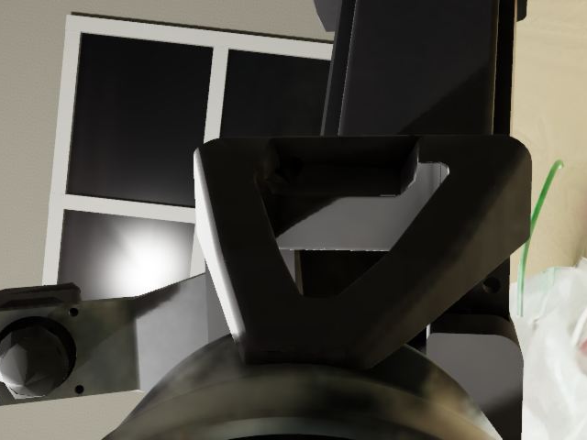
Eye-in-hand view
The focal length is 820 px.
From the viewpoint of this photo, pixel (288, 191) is 16.1 centimetres away.
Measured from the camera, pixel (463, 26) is 34.2 centimetres away.
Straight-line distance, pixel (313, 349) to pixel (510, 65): 26.2 centimetres.
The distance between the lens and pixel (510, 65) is 33.7 centimetres.
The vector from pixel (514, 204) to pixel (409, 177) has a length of 2.0 centimetres.
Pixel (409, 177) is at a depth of 15.9 centimetres.
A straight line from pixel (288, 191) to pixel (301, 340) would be 6.2 centimetres long.
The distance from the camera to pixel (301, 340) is 10.3 centimetres.
